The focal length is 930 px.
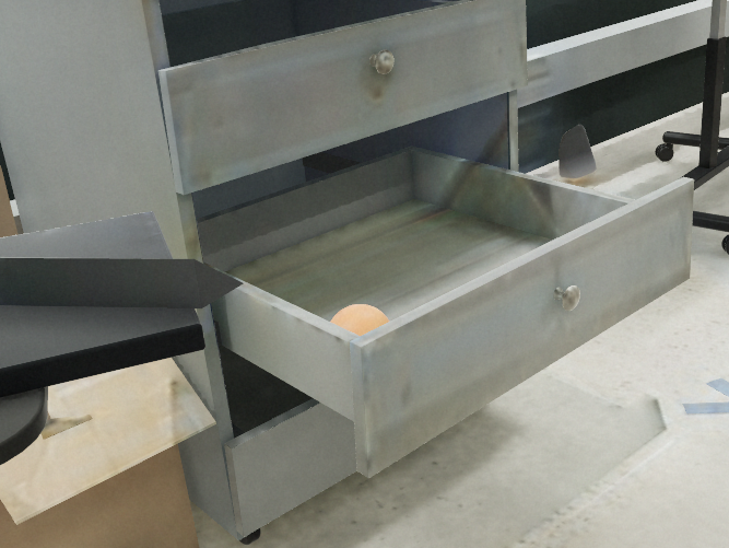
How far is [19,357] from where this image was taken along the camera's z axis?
1.937 ft

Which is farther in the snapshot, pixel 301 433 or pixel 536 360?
pixel 301 433

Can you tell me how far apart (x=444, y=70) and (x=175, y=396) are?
0.58 metres

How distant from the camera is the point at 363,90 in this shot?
3.993 feet

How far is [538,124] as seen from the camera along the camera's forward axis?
2.60 meters

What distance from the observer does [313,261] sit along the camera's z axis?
55.86 inches

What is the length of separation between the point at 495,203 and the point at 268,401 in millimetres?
492

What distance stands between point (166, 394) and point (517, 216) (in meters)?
0.61

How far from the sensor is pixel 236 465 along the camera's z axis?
1.24 meters

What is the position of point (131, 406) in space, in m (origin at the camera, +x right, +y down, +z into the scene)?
(-0.296, 0.168, 1.186)

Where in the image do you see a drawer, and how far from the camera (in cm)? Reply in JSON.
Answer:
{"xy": [325, 83], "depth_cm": 117.3}

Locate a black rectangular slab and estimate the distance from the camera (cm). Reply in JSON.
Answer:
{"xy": [71, 339], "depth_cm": 60.7}

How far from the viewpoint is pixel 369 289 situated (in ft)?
4.30

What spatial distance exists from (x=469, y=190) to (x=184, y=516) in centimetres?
67.7

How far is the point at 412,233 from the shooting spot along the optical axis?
58.66 inches

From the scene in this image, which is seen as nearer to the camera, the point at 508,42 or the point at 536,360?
the point at 536,360

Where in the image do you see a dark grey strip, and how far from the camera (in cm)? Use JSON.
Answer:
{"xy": [133, 292], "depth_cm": 64.0}

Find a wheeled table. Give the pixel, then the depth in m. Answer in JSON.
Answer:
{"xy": [710, 138], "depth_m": 2.478}

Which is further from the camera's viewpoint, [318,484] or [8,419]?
[318,484]

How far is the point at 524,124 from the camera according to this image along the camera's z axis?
2559 millimetres

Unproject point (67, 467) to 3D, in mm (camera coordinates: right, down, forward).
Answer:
(-355, 231, 1111)
